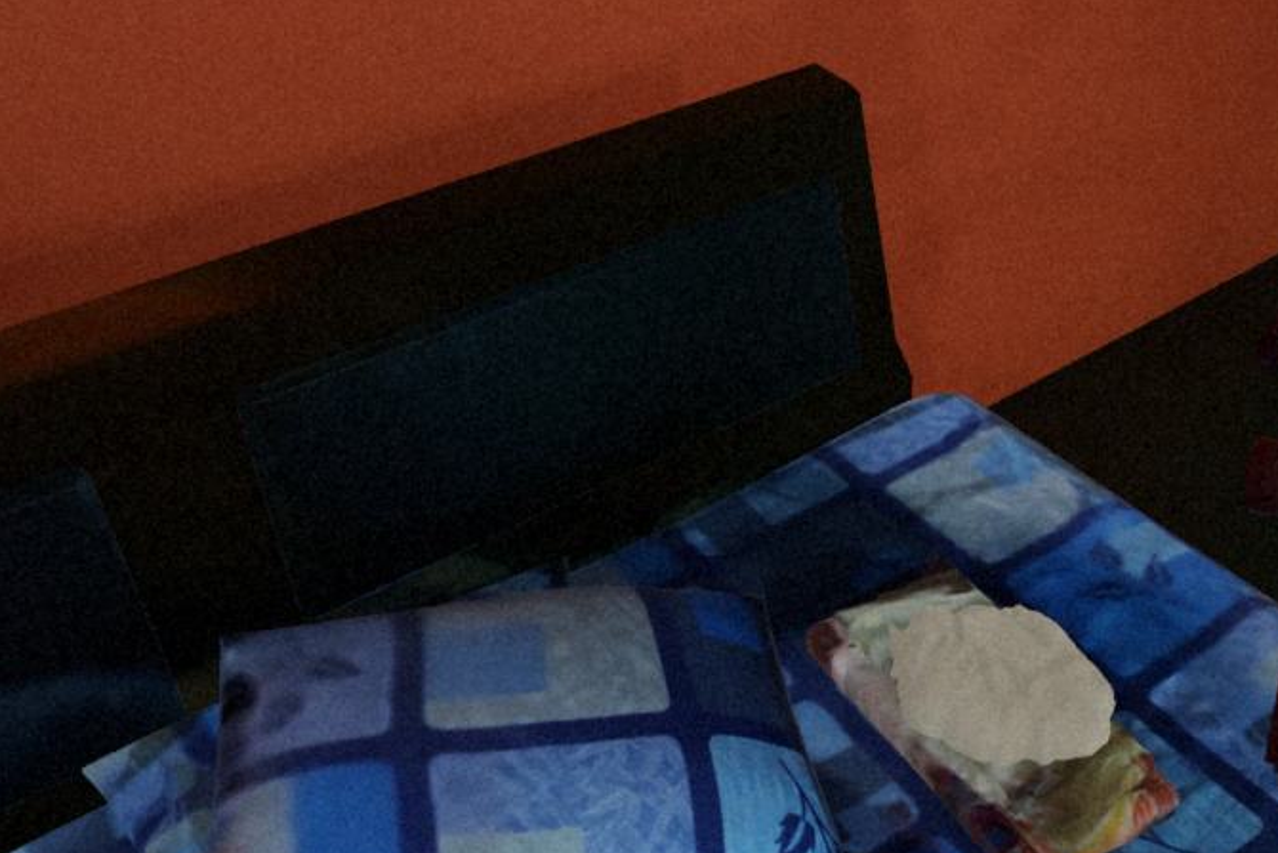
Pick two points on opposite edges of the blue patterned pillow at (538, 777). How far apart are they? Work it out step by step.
True size: about 51.3 cm
Edges: (206, 845), (799, 725)
Size in pixels = sqrt((799 - 206)^2 + (845 - 725)^2) = 605 px
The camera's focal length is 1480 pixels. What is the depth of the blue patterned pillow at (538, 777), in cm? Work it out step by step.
Distance = focal length * true size / size in pixels = 1480 * 51.3 / 605 = 125.5 cm
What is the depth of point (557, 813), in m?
1.214
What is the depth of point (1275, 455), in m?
1.157
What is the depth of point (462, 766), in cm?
120.7
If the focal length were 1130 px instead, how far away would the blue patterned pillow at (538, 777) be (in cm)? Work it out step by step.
Distance = focal length * true size / size in pixels = 1130 * 51.3 / 605 = 95.8 cm
